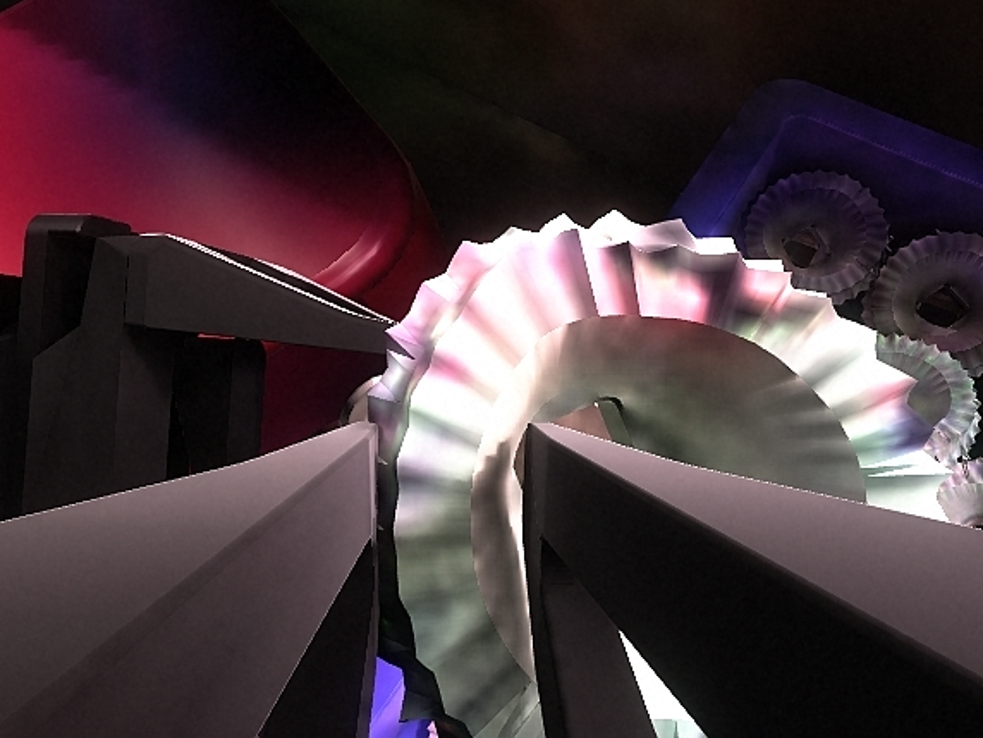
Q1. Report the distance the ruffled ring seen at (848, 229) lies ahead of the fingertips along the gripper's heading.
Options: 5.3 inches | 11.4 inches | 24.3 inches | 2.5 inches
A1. 11.4 inches

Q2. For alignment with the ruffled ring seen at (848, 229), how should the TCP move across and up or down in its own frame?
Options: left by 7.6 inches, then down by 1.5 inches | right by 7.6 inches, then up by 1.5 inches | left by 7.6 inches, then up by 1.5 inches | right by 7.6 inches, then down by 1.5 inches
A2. right by 7.6 inches, then down by 1.5 inches

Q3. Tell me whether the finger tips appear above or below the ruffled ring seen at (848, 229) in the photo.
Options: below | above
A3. below

